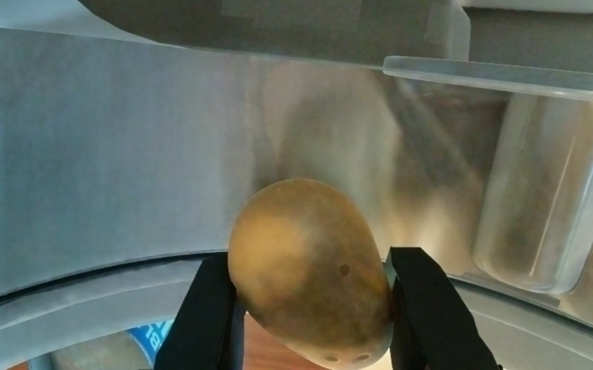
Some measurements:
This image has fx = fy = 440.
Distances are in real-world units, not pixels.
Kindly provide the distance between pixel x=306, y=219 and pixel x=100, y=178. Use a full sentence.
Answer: As the crow flies, pixel x=306, y=219 to pixel x=100, y=178 is 67 mm.
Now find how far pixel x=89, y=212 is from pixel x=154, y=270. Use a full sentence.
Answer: distance from pixel x=154, y=270 to pixel x=89, y=212 is roughly 32 mm
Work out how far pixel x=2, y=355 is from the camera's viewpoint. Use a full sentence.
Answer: The depth of pixel x=2, y=355 is 143 mm.
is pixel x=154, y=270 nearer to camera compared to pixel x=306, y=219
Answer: no
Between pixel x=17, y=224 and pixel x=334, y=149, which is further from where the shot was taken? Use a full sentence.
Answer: Between pixel x=334, y=149 and pixel x=17, y=224, the more distant from the lens is pixel x=334, y=149.
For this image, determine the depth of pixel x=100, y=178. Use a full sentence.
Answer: From the lens, pixel x=100, y=178 is about 130 mm away.
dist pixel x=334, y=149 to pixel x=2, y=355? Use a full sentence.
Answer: A straight line from pixel x=334, y=149 to pixel x=2, y=355 would be 130 mm long.
